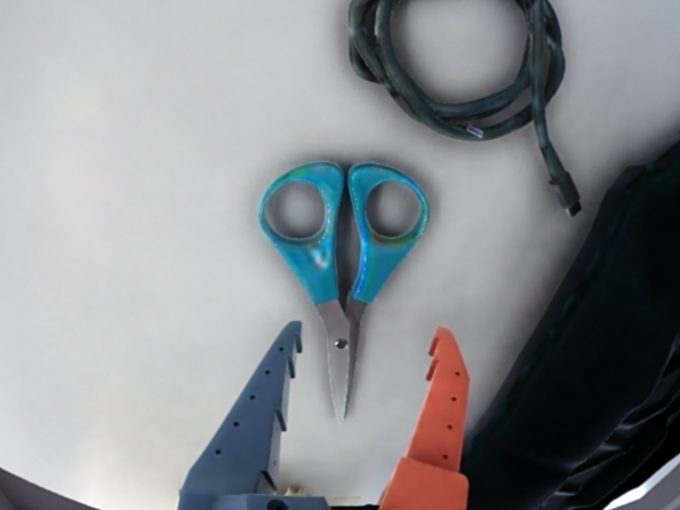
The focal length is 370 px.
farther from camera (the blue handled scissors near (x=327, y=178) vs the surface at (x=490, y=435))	The surface at (x=490, y=435).
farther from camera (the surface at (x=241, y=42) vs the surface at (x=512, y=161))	The surface at (x=512, y=161).
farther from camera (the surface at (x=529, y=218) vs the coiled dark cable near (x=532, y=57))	The surface at (x=529, y=218).
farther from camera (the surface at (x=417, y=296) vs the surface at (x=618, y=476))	The surface at (x=618, y=476).
